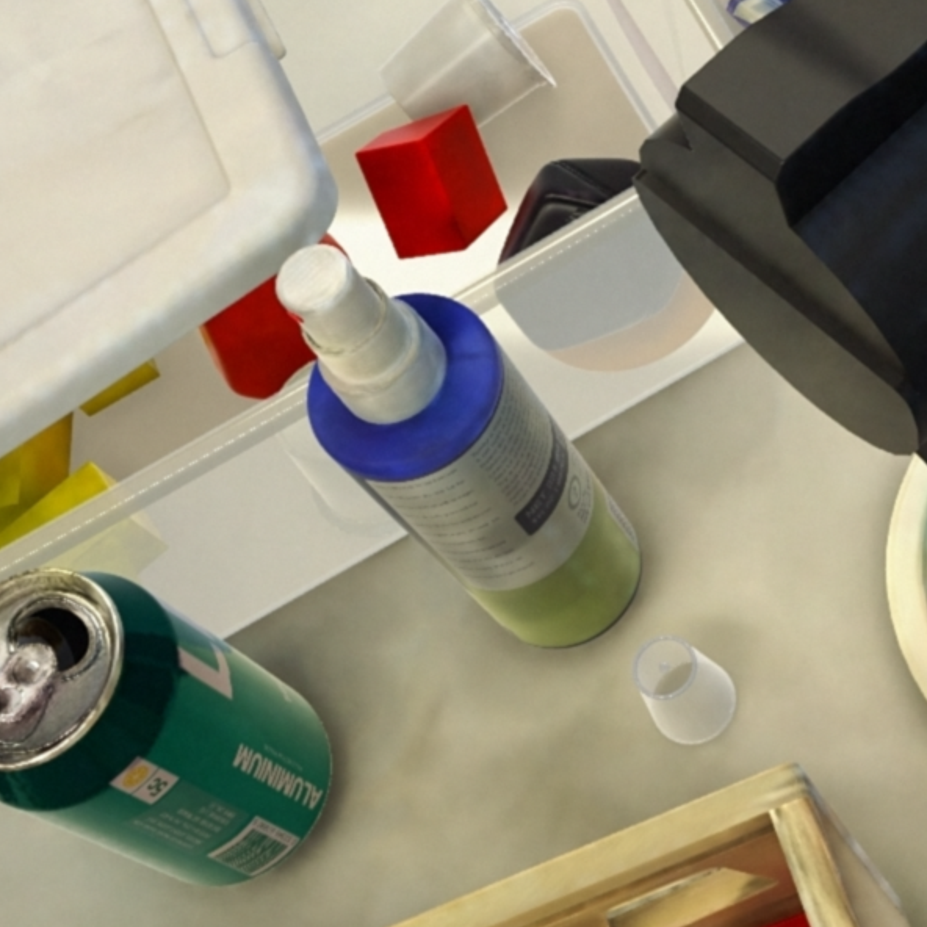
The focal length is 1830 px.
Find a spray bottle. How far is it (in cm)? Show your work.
Pixel: (459, 490)
Edges: (412, 536), (554, 418)
Size in pixels = √((554 - 412)² + (536 - 418)²) = 185 px
Actual size ≈ 4.9 cm
Distance = focal length × actual size / size in pixels = 1830 × 4.9 / 185 = 48.5 cm
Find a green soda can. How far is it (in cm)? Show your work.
Pixel: (173, 763)
Edges: (84, 838), (180, 612)
Size in pixels = √((180 - 84)² + (838 - 612)²) = 246 px
Actual size ≈ 6.5 cm
Distance = focal length × actual size / size in pixels = 1830 × 6.5 / 246 = 48.4 cm
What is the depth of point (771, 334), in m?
0.27
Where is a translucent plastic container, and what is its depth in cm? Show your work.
Pixel: (468, 39)
Edges: (406, 114), (511, 26)
Size in pixels = √((511 - 406)² + (114 - 26)²) = 137 px
Actual size ≈ 4.8 cm
Distance = focal length × actual size / size in pixels = 1830 × 4.8 / 137 = 64.1 cm
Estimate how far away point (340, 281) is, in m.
0.41
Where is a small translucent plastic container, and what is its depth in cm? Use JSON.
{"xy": [710, 708], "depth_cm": 52.8}
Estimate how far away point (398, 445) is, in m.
0.45
